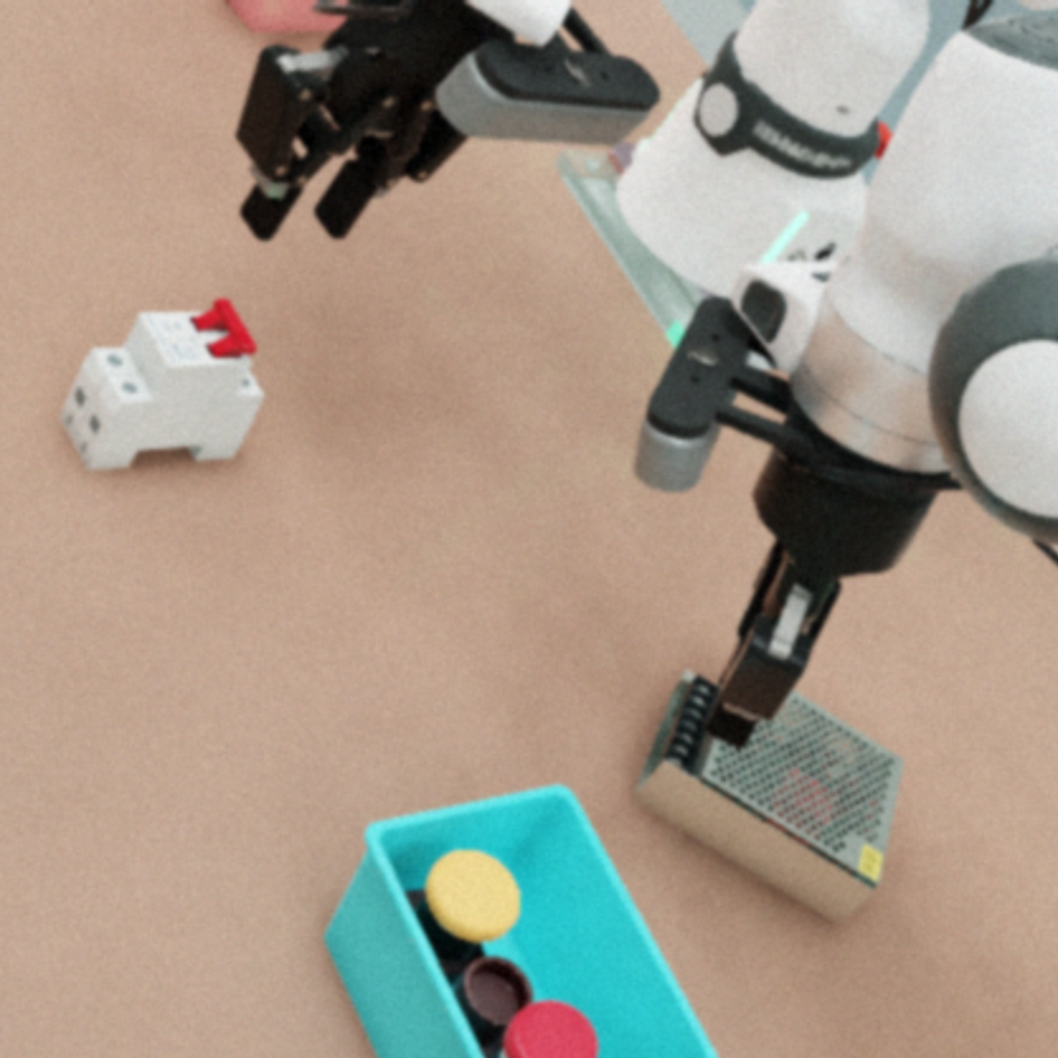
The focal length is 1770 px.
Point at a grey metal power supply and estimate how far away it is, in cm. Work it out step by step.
Pixel: (731, 805)
Edges: (665, 715), (884, 849)
Size in the image = sqrt((884 - 665)**2 + (849 - 715)**2) = 257 px
Real size ~ 13.8 cm
Distance from the camera = focal length * real size / size in the image = 1770 * 13.8 / 257 = 95.0 cm
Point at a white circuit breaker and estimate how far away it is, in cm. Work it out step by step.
Pixel: (201, 402)
Edges: (66, 402), (251, 375)
Size in the image = sqrt((251 - 66)**2 + (402 - 375)**2) = 187 px
Real size ~ 9.0 cm
Distance from the camera = focal length * real size / size in the image = 1770 * 9.0 / 187 = 85.2 cm
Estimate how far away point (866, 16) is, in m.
1.139
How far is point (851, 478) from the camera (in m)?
0.729
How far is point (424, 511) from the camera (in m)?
0.975
